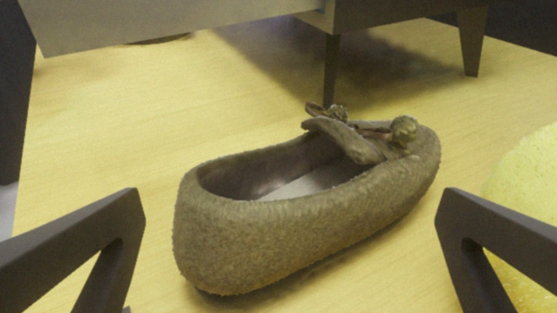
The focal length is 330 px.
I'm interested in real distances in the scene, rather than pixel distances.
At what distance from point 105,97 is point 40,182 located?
0.18 m

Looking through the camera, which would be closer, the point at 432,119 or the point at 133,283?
the point at 133,283

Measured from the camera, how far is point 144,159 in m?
0.35

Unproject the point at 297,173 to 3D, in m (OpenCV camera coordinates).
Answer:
(0.015, 0.014, 0.274)

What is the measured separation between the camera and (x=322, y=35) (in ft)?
2.22

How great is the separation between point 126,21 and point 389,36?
1.830ft

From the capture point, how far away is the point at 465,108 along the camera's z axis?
1.412 feet

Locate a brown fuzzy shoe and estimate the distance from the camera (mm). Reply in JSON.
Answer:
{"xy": [285, 189], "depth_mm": 264}

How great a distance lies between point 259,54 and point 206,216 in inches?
18.32

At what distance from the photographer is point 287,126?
0.40 metres

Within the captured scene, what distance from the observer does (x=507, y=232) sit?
0.07 m

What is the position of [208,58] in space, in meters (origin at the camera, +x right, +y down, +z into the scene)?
(-0.121, -0.170, 0.576)

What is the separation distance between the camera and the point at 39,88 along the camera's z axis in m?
0.48

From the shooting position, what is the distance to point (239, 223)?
6.90 inches

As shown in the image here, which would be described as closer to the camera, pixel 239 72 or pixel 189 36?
pixel 239 72

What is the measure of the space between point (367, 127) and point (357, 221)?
8.3cm

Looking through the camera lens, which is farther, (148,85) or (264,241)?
(148,85)

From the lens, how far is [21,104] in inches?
50.55
